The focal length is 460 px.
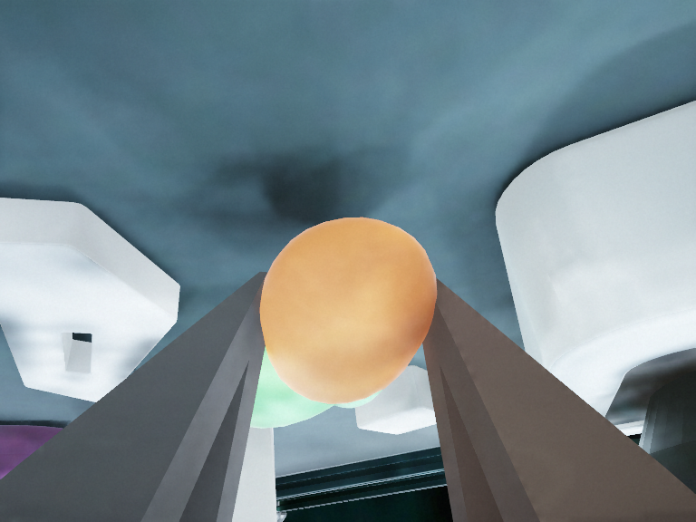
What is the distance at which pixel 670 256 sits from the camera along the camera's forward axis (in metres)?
0.085

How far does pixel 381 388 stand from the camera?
96 mm

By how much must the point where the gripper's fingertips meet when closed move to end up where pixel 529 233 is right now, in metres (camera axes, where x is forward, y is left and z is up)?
(0.011, -0.042, 0.014)

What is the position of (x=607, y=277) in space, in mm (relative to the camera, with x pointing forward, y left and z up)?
(89, -50, -3)

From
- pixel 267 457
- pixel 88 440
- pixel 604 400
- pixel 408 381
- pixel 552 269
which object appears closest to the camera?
pixel 88 440

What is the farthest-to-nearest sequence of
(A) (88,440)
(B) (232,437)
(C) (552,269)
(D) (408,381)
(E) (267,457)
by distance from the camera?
1. (D) (408,381)
2. (E) (267,457)
3. (C) (552,269)
4. (B) (232,437)
5. (A) (88,440)

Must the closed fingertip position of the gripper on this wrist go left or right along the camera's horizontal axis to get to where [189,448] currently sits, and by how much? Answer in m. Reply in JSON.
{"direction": "left", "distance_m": 0.020}

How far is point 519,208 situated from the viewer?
10.9 cm

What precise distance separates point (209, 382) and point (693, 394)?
0.404 feet

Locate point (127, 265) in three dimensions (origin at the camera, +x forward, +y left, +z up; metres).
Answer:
(0.116, 0.055, -0.001)

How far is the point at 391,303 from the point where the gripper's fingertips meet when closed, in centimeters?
2.5

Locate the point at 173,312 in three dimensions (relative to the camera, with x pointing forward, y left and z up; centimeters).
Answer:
(13.3, 5.0, -1.5)

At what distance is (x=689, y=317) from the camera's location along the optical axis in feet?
0.269

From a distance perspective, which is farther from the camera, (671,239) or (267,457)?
(267,457)

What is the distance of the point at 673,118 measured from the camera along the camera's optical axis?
0.097 m

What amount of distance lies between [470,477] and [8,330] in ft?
0.410

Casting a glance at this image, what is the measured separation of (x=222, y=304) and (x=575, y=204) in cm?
7.5

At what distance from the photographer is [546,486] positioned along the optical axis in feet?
0.167

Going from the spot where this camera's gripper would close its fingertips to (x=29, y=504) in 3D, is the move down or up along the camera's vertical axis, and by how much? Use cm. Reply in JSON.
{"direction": "down", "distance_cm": 1.8}

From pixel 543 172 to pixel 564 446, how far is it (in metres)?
0.068

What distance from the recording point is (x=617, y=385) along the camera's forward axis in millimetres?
120

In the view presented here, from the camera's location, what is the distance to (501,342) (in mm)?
72

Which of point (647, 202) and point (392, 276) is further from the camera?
point (647, 202)

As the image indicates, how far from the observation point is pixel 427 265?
0.076m

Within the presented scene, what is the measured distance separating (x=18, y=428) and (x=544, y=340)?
25.6 centimetres

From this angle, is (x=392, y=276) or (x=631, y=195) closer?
(x=392, y=276)

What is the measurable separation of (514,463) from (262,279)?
0.053m
